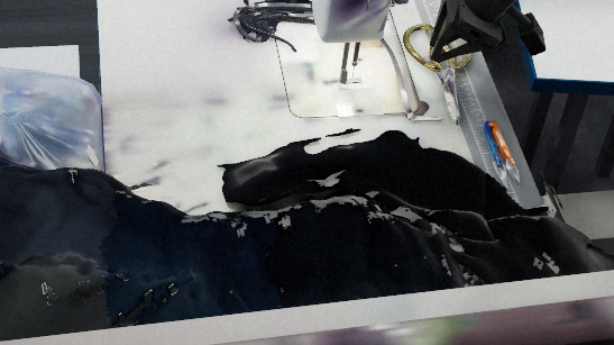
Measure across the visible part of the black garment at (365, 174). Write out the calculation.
Actual size: about 28.8 cm
Endpoints: (257, 157), (484, 193)
Size in the image = sqrt((484 - 257)^2 + (193 - 157)^2) = 230 px
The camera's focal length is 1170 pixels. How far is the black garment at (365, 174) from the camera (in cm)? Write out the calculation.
Distance from the camera = focal length * actual size / size in the image = 1170 * 28.8 / 230 = 146.5 cm
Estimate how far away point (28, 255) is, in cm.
115.8
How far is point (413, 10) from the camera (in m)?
1.73
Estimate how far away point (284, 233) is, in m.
1.29
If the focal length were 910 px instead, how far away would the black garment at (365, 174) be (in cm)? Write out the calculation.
Distance from the camera = focal length * actual size / size in the image = 910 * 28.8 / 230 = 113.9 cm
